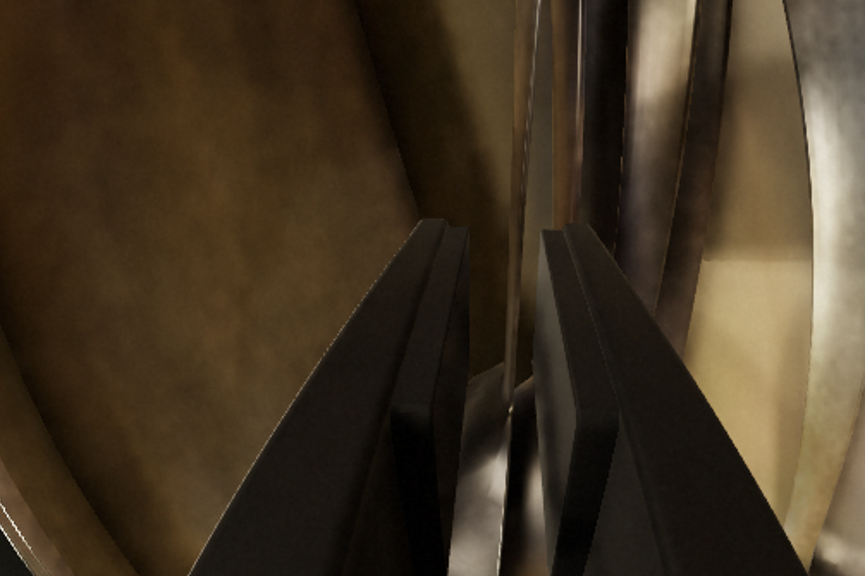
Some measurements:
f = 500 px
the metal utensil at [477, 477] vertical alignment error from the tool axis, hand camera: down: 4.5 cm
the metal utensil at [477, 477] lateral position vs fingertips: left: 0.6 cm
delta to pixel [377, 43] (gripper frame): left: 3.8 cm; up: 4.2 cm; forward: 8.6 cm
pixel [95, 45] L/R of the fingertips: left
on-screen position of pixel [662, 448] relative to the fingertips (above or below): below
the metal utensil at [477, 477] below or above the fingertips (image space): below
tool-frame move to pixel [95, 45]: left: 9.8 cm; up: 5.2 cm; forward: 3.3 cm
